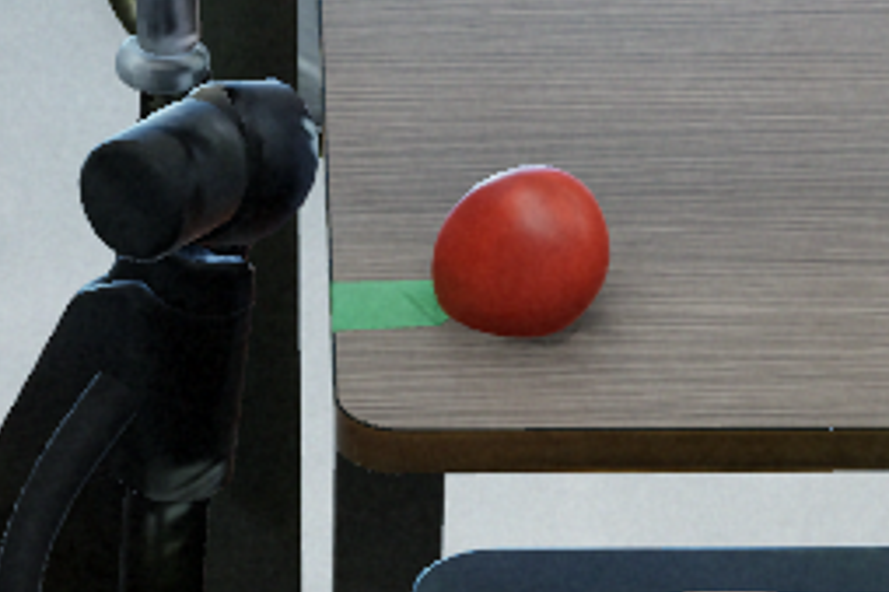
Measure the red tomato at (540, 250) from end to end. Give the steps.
True size ≈ 4.6 cm
Opposite edges: (434, 250), (609, 250)
Size in pixels = 609 − 434 = 175 px
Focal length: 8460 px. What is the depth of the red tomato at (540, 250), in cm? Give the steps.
Depth = focal length × true size ÷ size in pixels = 8460 × 4.6 ÷ 175 = 222.4 cm
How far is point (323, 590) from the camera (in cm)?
339.3
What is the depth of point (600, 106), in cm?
233.0
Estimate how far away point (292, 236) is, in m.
2.530
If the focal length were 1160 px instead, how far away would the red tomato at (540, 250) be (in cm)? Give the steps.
Depth = focal length × true size ÷ size in pixels = 1160 × 4.6 ÷ 175 = 30.5 cm
